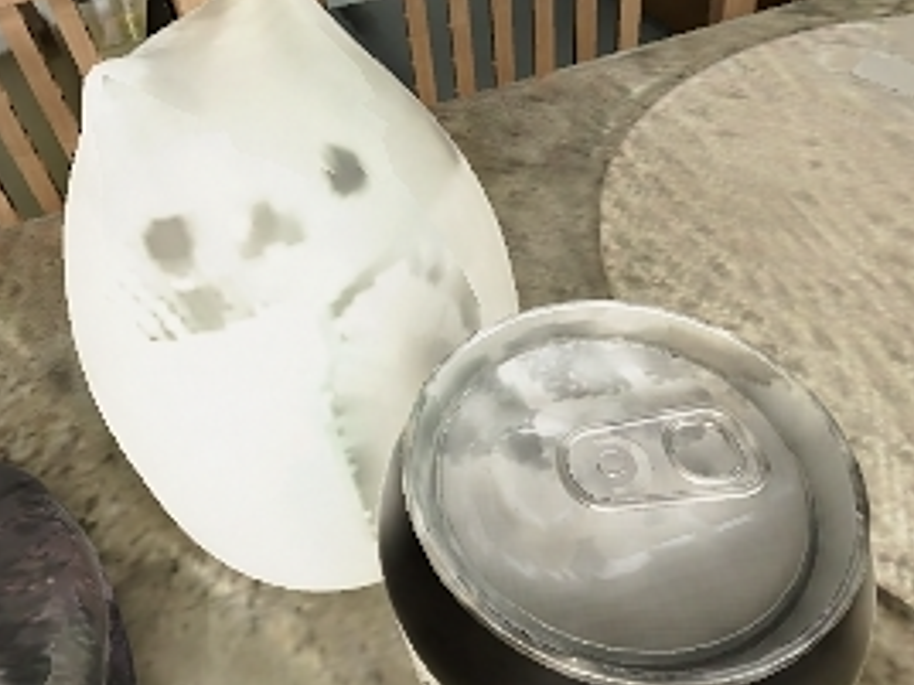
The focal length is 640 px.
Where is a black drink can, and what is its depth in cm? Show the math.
Location: (676, 604)
Edge pixels: (406, 646), (862, 471)
Size in the image = sqrt((862 - 406)^2 + (646 - 471)^2) = 488 px
Physical size ≈ 6.0 cm
Depth = focal length * physical size / size in the image = 640 * 6.0 / 488 = 7.9 cm
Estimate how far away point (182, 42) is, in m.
0.123
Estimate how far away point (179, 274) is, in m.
0.119
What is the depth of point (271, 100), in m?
0.122
